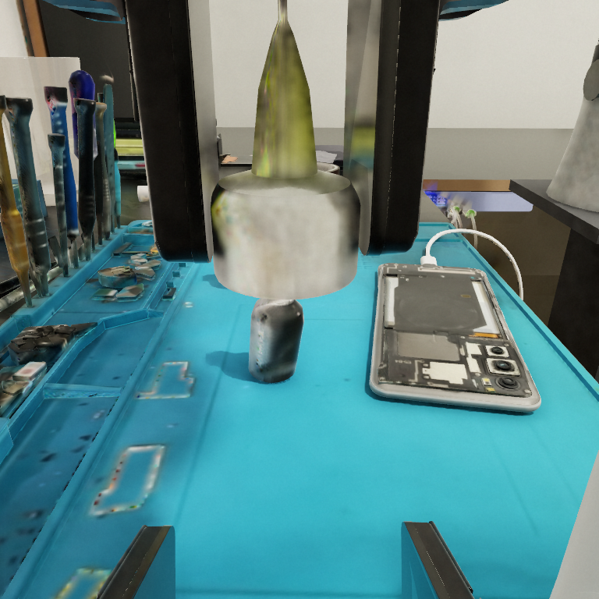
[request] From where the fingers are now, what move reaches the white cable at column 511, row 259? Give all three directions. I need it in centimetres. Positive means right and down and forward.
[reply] [18.7, -9.3, 32.3]
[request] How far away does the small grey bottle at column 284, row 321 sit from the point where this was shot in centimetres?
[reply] 21.7
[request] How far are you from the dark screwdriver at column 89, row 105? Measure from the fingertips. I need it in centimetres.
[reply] 29.6
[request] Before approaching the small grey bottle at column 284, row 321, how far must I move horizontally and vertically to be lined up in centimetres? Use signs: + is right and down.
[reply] [-0.4, -4.9]
